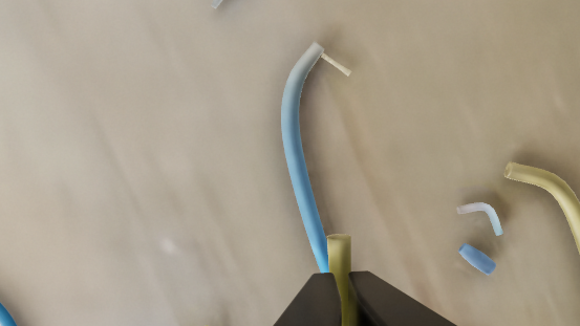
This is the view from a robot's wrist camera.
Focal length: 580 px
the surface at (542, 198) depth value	164mm
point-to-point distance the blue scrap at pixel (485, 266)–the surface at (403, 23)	71mm
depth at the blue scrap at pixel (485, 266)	159mm
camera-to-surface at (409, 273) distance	164mm
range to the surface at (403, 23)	163mm
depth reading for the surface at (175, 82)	163mm
